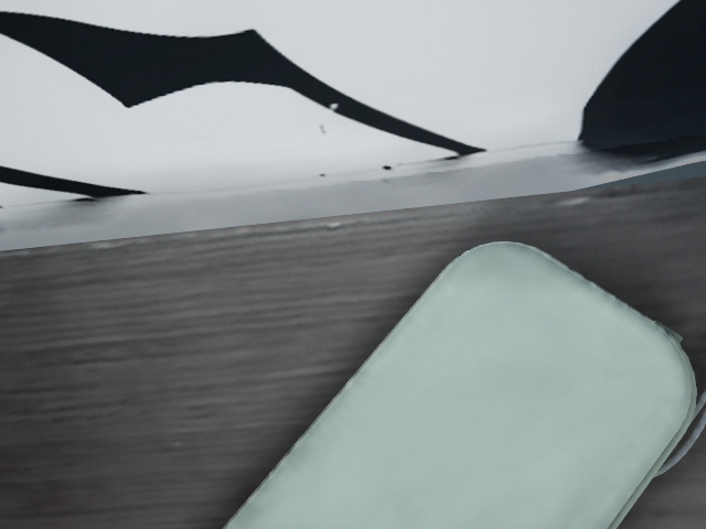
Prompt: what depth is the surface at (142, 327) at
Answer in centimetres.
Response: 25.8 cm

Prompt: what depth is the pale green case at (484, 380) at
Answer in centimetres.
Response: 18.4 cm

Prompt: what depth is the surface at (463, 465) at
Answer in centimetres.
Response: 17.6 cm

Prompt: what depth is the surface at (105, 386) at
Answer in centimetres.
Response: 25.2 cm

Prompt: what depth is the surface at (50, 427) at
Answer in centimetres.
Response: 25.0 cm

